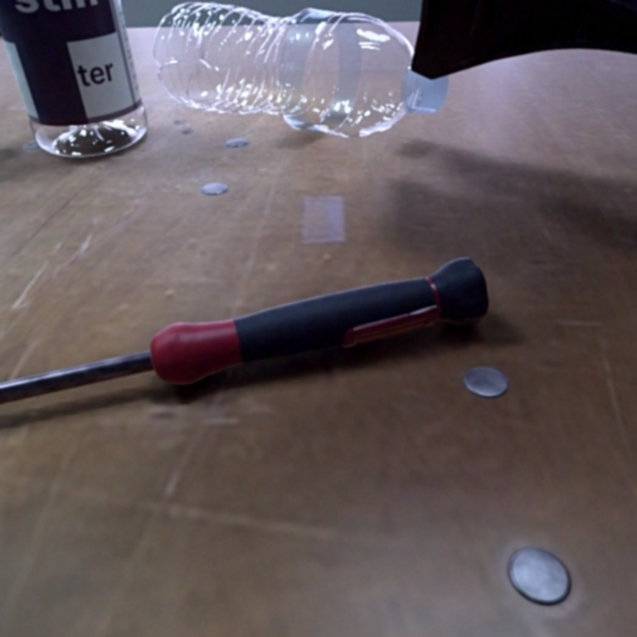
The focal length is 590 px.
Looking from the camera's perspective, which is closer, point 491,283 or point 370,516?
point 370,516

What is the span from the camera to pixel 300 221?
0.271 m

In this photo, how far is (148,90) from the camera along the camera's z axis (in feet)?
1.466

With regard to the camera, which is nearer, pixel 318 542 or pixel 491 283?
pixel 318 542

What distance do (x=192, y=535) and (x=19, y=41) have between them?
0.279 m

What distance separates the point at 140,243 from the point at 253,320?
10.3 cm

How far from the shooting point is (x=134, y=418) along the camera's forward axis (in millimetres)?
176

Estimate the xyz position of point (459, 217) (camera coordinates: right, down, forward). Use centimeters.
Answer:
(6.4, -4.6, 26.8)

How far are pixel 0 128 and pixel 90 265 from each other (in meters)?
0.210

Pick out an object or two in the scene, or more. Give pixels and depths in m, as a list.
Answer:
- clear bottle (304, 62): 0.320 m

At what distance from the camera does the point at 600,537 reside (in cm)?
13.9

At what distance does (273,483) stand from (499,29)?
200 mm

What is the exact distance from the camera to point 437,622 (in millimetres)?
125

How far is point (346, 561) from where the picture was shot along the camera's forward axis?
5.39 inches

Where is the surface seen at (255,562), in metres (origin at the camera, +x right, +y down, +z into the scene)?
(-0.015, 0.057, 0.138)

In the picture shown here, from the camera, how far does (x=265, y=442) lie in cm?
16.7

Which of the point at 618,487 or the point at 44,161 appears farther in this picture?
the point at 44,161

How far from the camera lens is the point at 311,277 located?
0.233m
